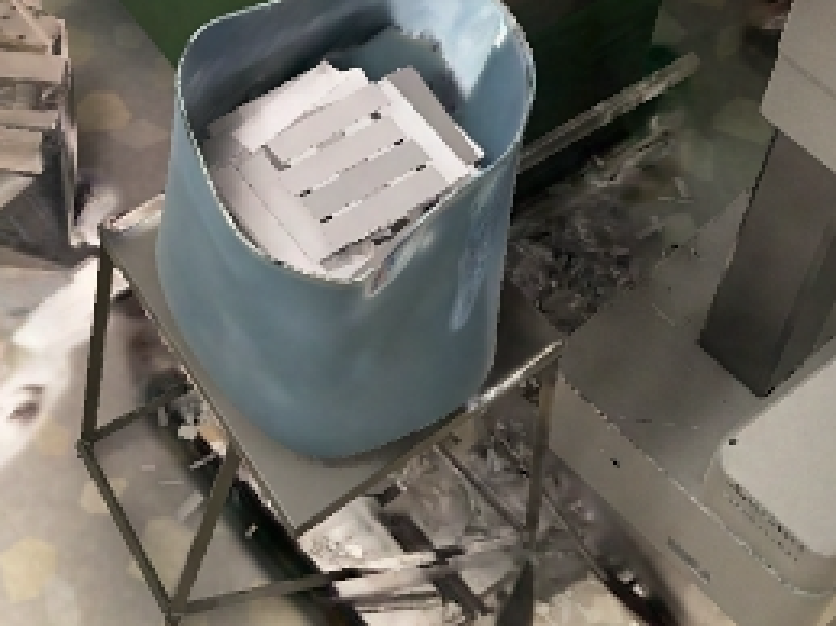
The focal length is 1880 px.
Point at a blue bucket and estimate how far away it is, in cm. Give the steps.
Location: (353, 343)
Edge pixels: (164, 183), (509, 226)
Apparent size = √((509 − 164)² + (226 − 183)²) = 348 px
Physical size ≈ 37.2 cm
Depth = focal length × physical size / apparent size = 1880 × 37.2 / 348 = 201.0 cm
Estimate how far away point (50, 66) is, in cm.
287.4
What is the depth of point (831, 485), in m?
2.388
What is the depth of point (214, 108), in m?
2.141
